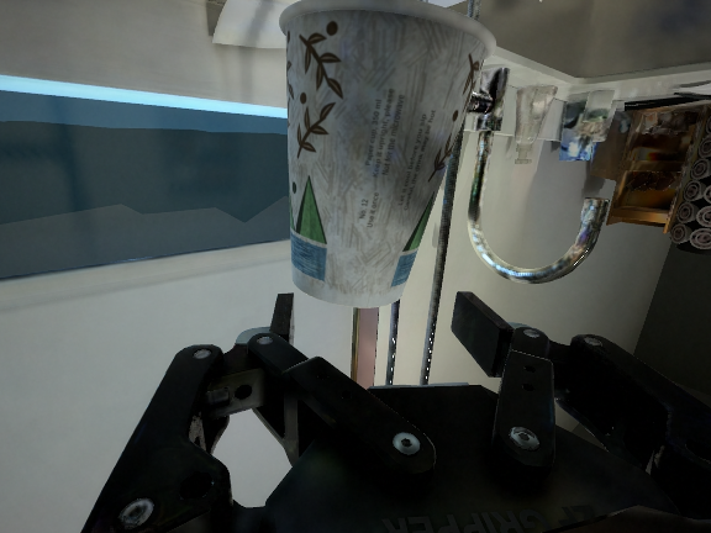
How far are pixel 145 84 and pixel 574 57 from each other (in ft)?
2.703

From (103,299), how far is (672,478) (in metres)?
0.552

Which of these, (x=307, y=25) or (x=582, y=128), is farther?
(x=582, y=128)

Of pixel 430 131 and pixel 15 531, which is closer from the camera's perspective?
pixel 430 131

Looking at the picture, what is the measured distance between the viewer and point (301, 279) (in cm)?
16.1

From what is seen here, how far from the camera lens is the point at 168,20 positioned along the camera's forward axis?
1.148 ft

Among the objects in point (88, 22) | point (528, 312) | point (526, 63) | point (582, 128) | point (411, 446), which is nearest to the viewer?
point (411, 446)

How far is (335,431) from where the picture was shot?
0.263 ft

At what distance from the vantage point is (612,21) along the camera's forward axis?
71.6cm

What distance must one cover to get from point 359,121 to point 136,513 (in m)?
0.121

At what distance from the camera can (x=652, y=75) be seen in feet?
2.245

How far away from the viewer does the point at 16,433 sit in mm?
421

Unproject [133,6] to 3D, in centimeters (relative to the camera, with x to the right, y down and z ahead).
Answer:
(-22.1, -25.8, 32.9)

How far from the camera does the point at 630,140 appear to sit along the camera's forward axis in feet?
3.651

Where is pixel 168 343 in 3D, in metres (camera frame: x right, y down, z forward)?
(-0.293, 0.120, 0.520)

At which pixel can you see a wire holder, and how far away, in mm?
(444, 233), 214 mm

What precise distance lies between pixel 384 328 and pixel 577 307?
1318 millimetres

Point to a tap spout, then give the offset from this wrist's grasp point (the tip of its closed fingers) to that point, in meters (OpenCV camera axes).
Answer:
[564, 267], offset (0.333, -0.017, 0.405)

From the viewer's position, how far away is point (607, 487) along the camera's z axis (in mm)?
71
